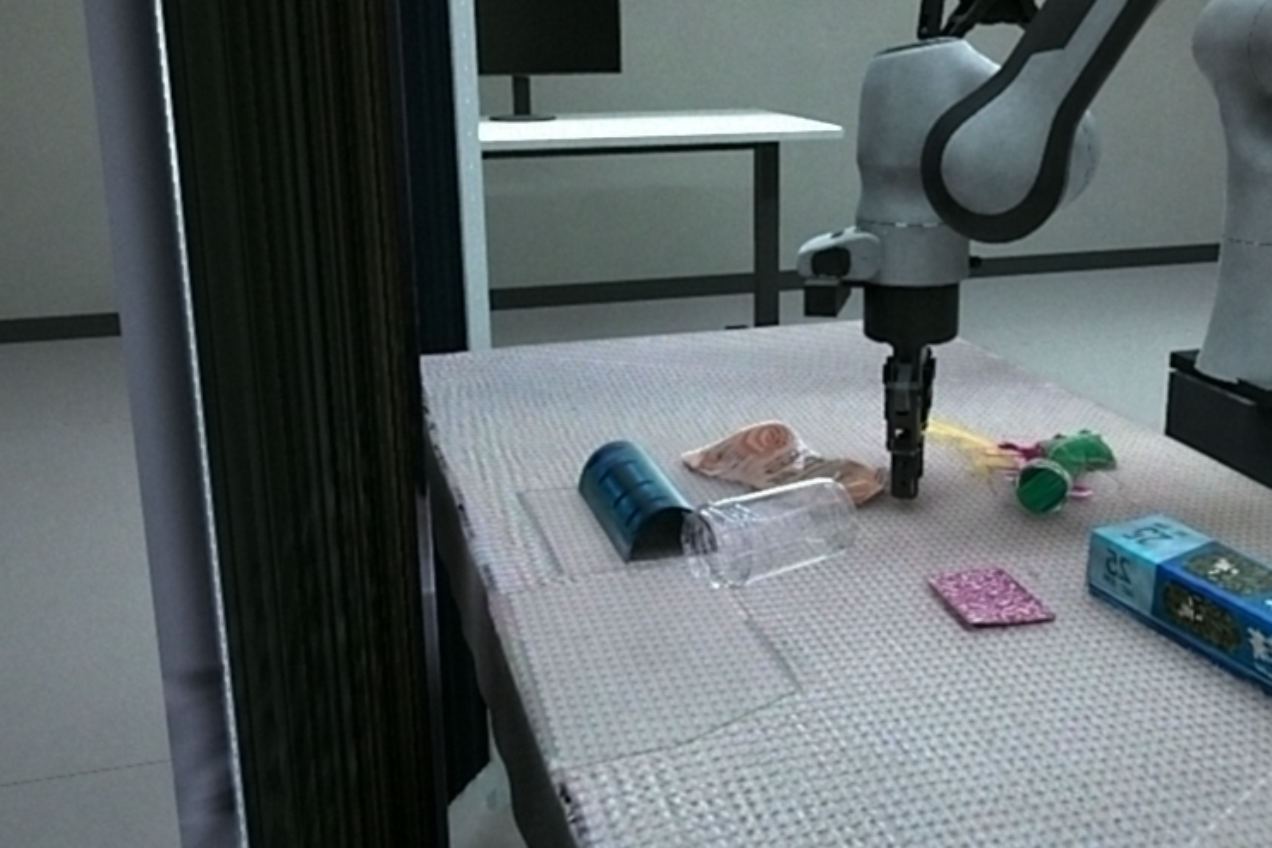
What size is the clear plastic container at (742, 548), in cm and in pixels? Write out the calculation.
Physical size ≈ 12.4 cm
Opposite edges: (684, 554), (858, 516)
Apparent size = √((858 − 684)² + (554 − 516)²) = 178 px
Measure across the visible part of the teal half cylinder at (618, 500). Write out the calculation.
Physical size ≈ 6.3 cm
Opposite edges: (595, 519), (660, 468)
Apparent size = √((660 − 595)² + (519 − 468)²) = 83 px
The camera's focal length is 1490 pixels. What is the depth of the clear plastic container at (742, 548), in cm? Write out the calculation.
Depth = focal length × physical size ÷ apparent size = 1490 × 12.4 ÷ 178 = 103.8 cm
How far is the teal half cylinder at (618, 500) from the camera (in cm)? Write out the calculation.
Depth = focal length × physical size ÷ apparent size = 1490 × 6.3 ÷ 83 = 113.1 cm
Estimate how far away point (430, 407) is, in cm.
144.8
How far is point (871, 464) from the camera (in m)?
1.27
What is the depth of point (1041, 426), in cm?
138.6
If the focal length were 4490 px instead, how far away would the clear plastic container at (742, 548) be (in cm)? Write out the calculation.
Depth = focal length × physical size ÷ apparent size = 4490 × 12.4 ÷ 178 = 312.8 cm
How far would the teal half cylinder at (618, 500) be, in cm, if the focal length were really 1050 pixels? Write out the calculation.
Depth = focal length × physical size ÷ apparent size = 1050 × 6.3 ÷ 83 = 79.7 cm
